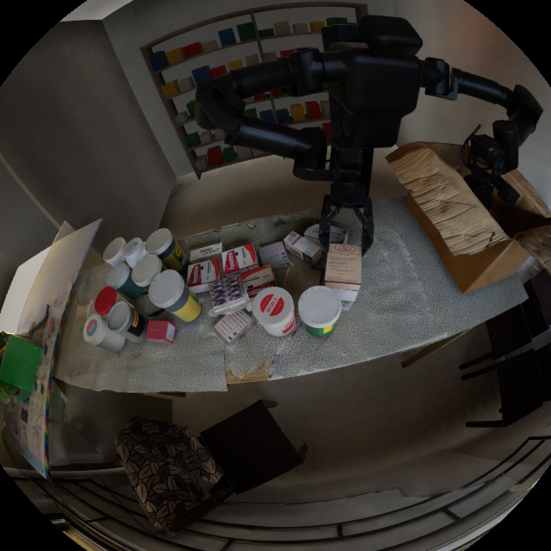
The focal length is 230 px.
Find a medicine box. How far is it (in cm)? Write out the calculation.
Position in the image: (346, 271)
Edges: (326, 265), (361, 268)
Span in the image = √((361 − 326)² + (268 − 265)²) = 35 px
Real span ≈ 7.5 cm
Depth = focal length × real span / span in the image = 230 × 7.5 / 35 = 49.3 cm
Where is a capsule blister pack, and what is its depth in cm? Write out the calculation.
Position in the image: (233, 286)
Edges: (211, 301), (246, 289)
Span in the image = √((246 − 211)² + (301 − 289)²) = 37 px
Real span ≈ 8.6 cm
Depth = focal length × real span / span in the image = 230 × 8.6 / 37 = 53.5 cm
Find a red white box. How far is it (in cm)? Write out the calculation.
Position in the image: (232, 260)
Edges: (223, 265), (256, 255)
Span in the image = √((256 − 223)² + (265 − 255)²) = 34 px
Real span ≈ 9.0 cm
Depth = focal length × real span / span in the image = 230 × 9.0 / 34 = 60.9 cm
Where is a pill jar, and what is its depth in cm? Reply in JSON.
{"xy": [123, 326], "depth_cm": 46.9}
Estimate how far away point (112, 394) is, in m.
0.896
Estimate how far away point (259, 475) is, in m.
0.783
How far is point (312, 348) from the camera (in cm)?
47.2
